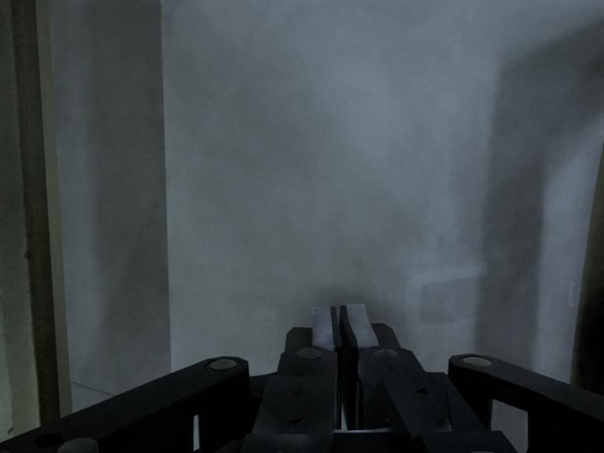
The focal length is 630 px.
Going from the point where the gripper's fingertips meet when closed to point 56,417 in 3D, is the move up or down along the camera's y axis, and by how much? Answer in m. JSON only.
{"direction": "down", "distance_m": 0.291}

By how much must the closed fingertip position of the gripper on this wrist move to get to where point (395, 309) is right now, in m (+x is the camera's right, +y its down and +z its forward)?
(0.019, -0.005, 0.014)

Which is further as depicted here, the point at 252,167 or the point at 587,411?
the point at 252,167

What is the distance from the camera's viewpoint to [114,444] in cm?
10.4

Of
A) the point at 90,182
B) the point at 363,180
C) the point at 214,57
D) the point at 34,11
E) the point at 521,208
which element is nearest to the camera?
the point at 521,208

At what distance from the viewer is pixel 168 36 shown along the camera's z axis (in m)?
0.225

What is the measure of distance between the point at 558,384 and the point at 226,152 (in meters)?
0.136

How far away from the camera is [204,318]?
0.775 feet

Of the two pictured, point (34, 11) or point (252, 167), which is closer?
point (252, 167)

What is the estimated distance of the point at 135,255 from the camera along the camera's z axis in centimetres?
83.9

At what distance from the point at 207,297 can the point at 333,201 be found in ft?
0.214

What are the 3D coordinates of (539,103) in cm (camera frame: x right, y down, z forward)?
(6.3, -3.2, 16.6)

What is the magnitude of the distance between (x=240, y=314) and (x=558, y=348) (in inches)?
4.22

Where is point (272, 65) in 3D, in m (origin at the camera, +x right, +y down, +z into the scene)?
(-0.010, -0.052, 0.205)

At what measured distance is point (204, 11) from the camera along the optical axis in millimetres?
216

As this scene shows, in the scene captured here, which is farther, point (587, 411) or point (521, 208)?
point (521, 208)

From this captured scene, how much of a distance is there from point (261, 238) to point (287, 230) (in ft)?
0.036

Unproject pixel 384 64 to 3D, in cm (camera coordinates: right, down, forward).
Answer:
(2.4, -4.8, 18.6)

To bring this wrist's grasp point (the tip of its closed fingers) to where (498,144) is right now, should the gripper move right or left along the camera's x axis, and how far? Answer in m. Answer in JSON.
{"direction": "right", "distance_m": 0.044}

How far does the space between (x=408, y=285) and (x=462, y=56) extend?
6.8cm

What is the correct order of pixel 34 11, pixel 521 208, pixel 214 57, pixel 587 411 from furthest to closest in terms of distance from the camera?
pixel 34 11 > pixel 214 57 > pixel 521 208 > pixel 587 411

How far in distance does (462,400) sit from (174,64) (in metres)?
0.165

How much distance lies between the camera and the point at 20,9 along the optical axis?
0.937 metres

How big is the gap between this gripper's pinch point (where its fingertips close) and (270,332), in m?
0.045

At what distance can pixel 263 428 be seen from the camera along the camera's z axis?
9.5cm

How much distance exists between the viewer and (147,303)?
2.759 ft

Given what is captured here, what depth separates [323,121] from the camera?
0.653ft
